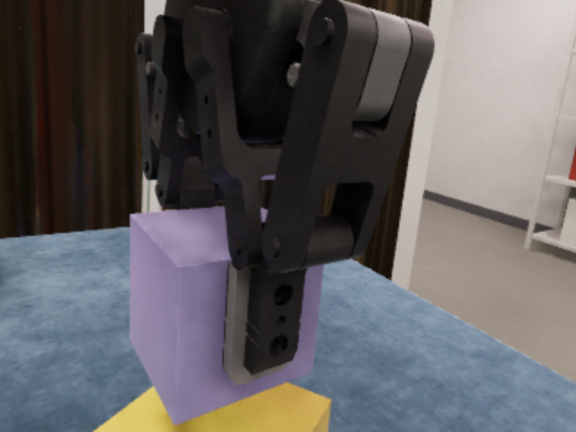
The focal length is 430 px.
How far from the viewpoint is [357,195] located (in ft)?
0.335

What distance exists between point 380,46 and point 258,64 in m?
0.035

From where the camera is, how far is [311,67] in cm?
8.1

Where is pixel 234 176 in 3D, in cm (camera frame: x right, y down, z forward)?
(-1.3, -1.0, 10.8)

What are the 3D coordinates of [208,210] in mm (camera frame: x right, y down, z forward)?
(-30, -3, 166)

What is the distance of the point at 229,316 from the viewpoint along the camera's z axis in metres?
0.125

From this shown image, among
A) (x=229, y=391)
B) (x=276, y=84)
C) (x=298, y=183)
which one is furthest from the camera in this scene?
(x=229, y=391)

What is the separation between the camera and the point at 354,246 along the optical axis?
10.5 centimetres

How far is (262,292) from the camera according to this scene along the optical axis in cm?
11.6

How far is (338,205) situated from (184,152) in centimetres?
7.0

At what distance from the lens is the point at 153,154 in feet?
0.568

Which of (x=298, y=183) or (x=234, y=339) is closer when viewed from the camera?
(x=298, y=183)

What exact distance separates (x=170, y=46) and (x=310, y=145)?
2.78 inches

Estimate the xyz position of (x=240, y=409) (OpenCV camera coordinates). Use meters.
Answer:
(-0.019, 0.078, 0.179)

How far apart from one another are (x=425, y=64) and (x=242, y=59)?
4.6 centimetres

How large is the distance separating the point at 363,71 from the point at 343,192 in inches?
1.39

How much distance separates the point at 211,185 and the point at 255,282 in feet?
0.208

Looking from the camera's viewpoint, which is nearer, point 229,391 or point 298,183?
point 298,183

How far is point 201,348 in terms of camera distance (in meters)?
0.126

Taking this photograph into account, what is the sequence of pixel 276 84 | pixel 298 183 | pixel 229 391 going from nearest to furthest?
1. pixel 298 183
2. pixel 276 84
3. pixel 229 391

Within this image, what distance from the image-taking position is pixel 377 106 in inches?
3.34

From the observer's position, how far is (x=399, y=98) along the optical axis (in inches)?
3.40
